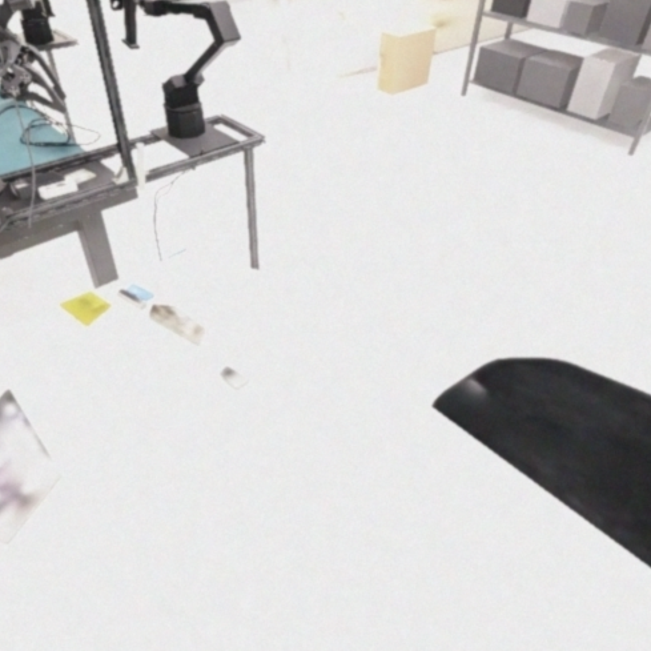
What distance is the spot at pixel (39,48) from the camera at? 181.8 centimeters
For the spot at pixel (17,132) and the spot at pixel (96,305), how much farther from the camera is the first? 43.4 centimeters
Find the distance between the spot at pixel (119,188) and the camera. 115.5 centimeters
Would the spot at pixel (100,192) be more than 300 centimeters from the camera in this shot? no
From this vantage point, how far off is the spot at pixel (229,27)? 105.6 centimeters
camera to the spot at pixel (16,213) distance pls 104.3 centimeters
Report the point-to-point distance between the spot at pixel (16,213) and the spot at pixel (229,27). 54.2 centimeters
